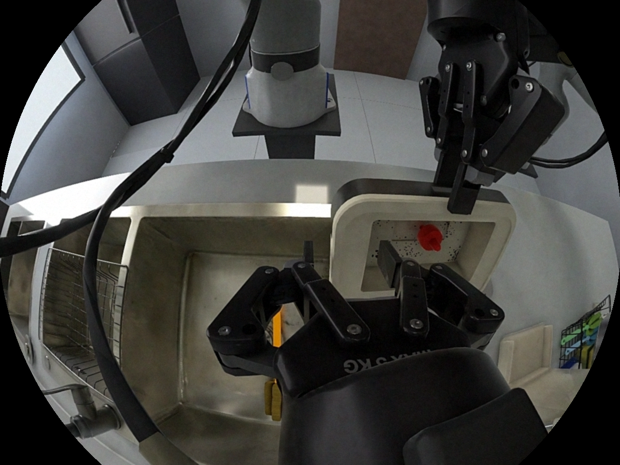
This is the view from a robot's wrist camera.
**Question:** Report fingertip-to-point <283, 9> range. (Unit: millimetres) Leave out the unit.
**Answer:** 297

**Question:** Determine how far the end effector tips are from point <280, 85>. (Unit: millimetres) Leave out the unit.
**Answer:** 277

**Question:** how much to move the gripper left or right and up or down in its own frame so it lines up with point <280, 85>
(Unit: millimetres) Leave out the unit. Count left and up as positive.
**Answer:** [76, 185]

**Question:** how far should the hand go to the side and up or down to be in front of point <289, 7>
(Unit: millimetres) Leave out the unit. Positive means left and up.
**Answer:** [54, 276]

